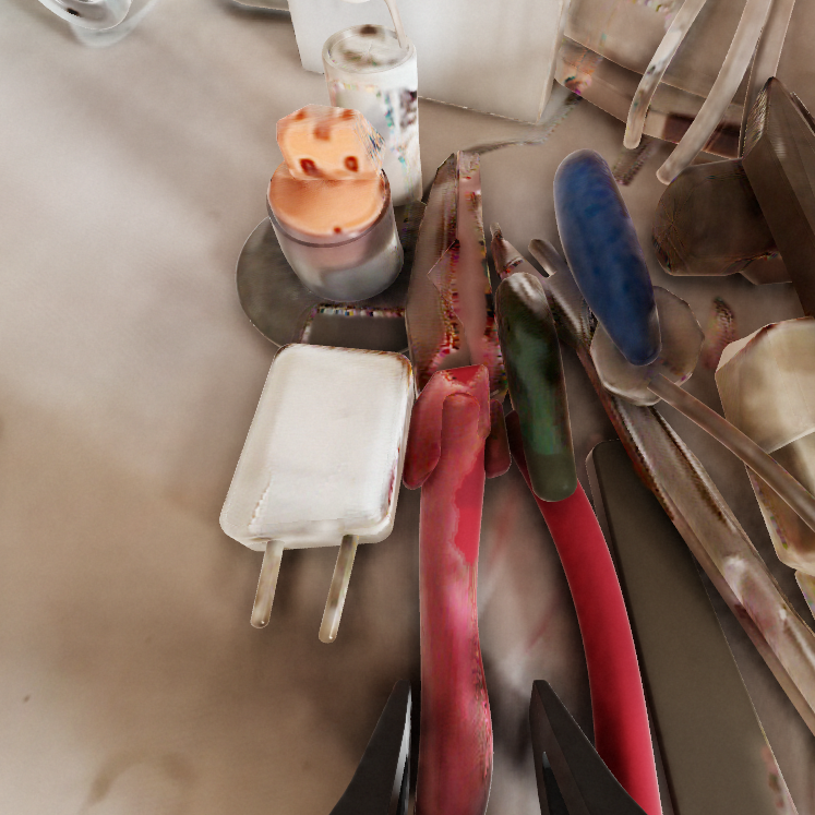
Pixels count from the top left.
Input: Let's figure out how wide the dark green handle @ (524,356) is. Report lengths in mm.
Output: About 17 millimeters.
